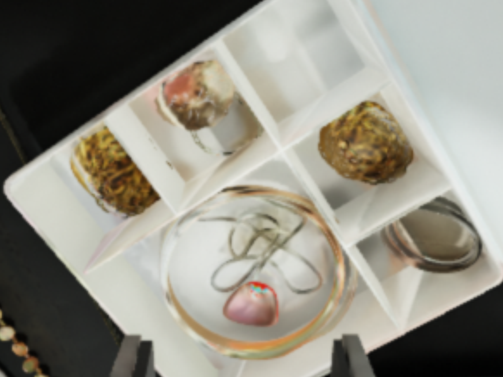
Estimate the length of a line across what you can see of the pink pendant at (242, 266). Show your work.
Actual size ≈ 3.2 cm
Edges: (212, 274), (298, 252)
Size in pixels = √((298 - 212)² + (274 - 252)²) = 89 px
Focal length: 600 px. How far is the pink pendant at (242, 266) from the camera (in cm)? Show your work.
Distance = focal length · actual size / size in pixels = 600 · 3.2 / 89 = 21.6 cm
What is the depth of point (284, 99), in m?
0.19
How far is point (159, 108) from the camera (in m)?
0.19
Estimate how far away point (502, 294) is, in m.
0.22
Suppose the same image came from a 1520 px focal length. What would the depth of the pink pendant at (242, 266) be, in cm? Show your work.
Distance = focal length · actual size / size in pixels = 1520 · 3.2 / 89 = 54.7 cm
